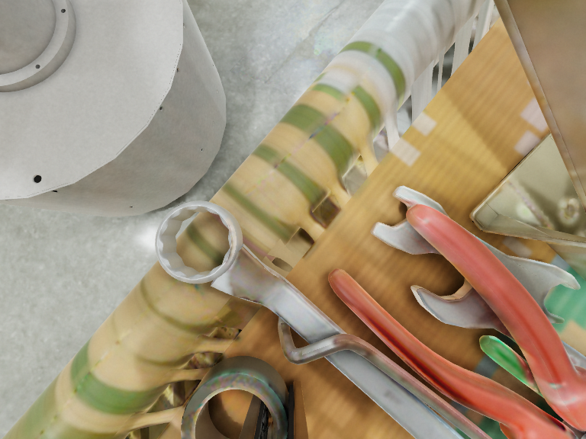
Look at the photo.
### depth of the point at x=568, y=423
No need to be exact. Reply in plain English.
The range from the camera to the point at x=568, y=423 is 11 centimeters.

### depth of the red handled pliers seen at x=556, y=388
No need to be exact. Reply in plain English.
The range from the camera to the red handled pliers seen at x=556, y=388 is 10 centimeters.

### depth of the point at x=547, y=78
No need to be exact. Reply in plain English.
The range from the camera to the point at x=547, y=78 is 8 centimeters.

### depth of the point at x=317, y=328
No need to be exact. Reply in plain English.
The range from the camera to the point at x=317, y=328 is 10 centimeters.

